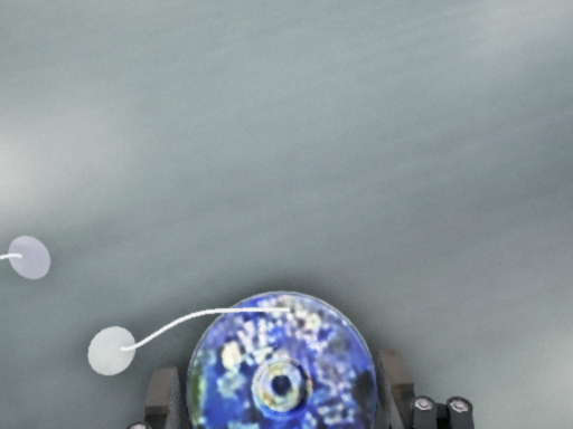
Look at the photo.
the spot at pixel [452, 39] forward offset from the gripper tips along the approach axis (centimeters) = 10.2
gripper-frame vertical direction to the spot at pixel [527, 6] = up
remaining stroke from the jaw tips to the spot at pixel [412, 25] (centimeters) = 10.7
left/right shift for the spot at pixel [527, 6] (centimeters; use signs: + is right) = 12.8
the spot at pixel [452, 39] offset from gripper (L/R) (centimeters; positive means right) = 8.9
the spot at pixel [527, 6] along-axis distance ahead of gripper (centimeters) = 11.2
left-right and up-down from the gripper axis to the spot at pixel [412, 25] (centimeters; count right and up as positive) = [7.0, 11.7]
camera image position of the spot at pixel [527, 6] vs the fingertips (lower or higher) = higher
